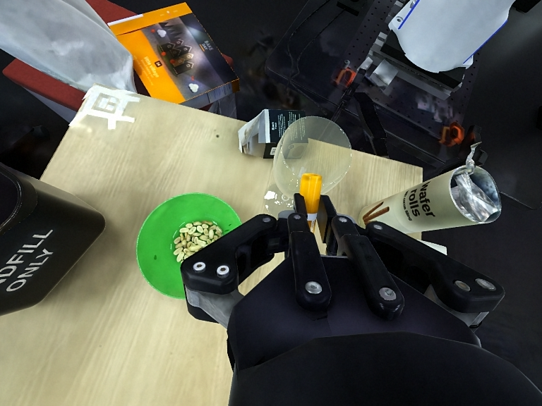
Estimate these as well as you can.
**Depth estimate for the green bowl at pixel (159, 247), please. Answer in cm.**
Depth: 34.4 centimeters.

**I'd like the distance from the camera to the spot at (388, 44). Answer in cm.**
Depth: 41.9 centimeters.

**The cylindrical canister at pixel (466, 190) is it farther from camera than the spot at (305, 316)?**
Yes.

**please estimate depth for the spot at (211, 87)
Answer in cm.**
61.9 centimeters or so.

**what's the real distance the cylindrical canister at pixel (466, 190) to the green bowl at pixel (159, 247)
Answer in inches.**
Around 16.9 inches.

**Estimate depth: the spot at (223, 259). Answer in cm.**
Depth: 9.0 centimeters.

